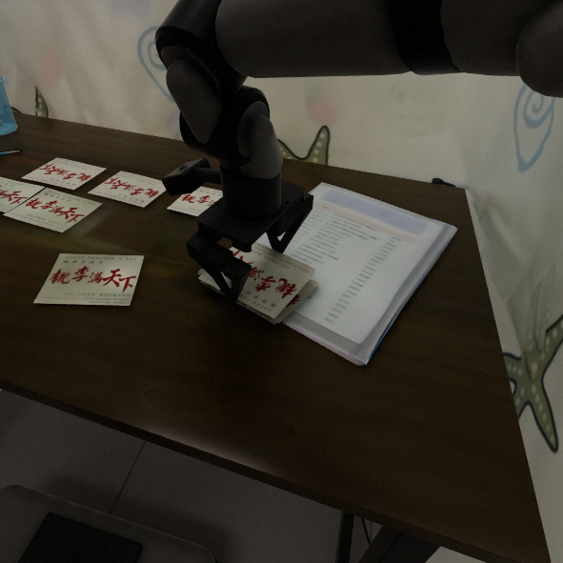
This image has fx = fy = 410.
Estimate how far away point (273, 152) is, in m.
0.33
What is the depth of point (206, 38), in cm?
24.8
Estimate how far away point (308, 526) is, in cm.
97.0
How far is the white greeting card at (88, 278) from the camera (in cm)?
48.7
